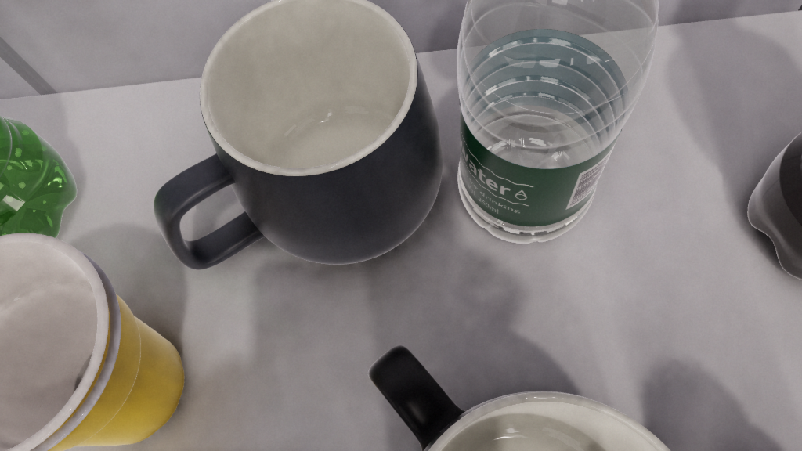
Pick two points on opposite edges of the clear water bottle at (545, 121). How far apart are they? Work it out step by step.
Real span: about 5.6 cm
Edge pixels: (459, 121), (626, 121)
Span in pixels = 626 - 459 = 167 px
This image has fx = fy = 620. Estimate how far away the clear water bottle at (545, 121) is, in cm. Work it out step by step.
Depth = focal length * real span / span in pixels = 620 * 5.6 / 167 = 20.8 cm
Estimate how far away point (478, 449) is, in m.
0.246
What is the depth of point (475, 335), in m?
0.270
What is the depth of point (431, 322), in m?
0.274
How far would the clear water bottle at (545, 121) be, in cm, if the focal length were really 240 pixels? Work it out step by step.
Depth = focal length * real span / span in pixels = 240 * 5.6 / 167 = 8.0 cm
